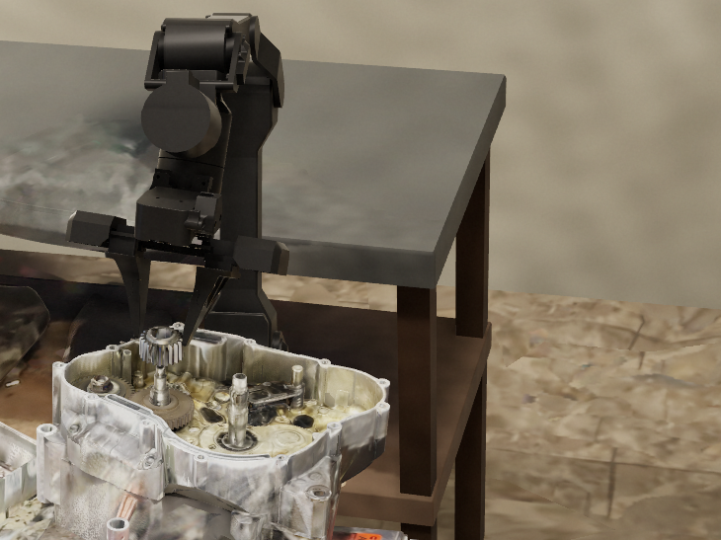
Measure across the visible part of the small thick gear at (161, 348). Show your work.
Physical span ≈ 3.7 cm
Opposite edges: (161, 325), (161, 365)
Apparent span = 365 - 325 = 40 px
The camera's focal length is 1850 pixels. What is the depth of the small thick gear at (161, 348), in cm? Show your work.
Depth = focal length · physical span / apparent span = 1850 · 3.7 / 40 = 171.1 cm
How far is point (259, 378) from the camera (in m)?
1.718
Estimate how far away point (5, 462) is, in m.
1.918
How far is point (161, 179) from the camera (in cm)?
156.5
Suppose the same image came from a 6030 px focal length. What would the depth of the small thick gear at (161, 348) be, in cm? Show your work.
Depth = focal length · physical span / apparent span = 6030 · 3.7 / 40 = 557.8 cm
